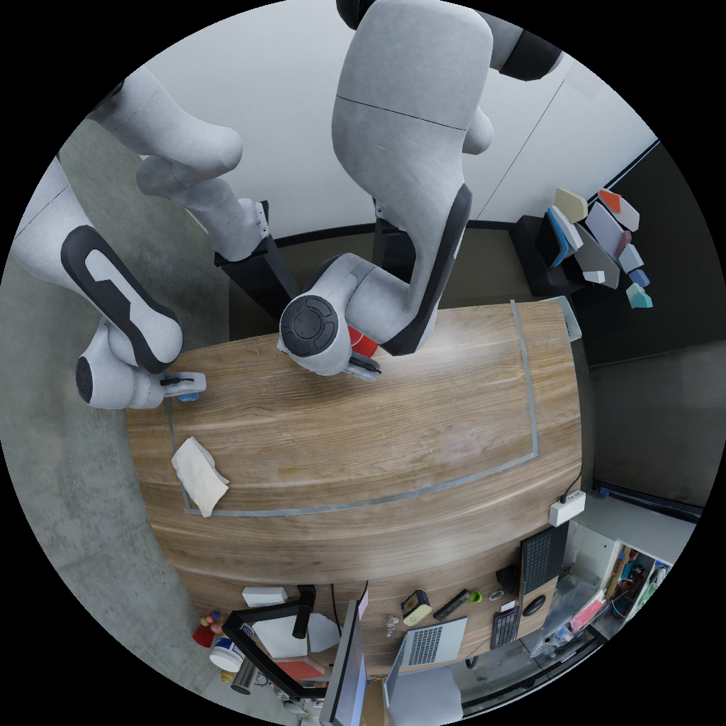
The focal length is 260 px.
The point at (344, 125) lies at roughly 0.128 m from the camera.
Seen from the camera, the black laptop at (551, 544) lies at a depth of 0.571 m.
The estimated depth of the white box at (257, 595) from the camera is 0.517 m.
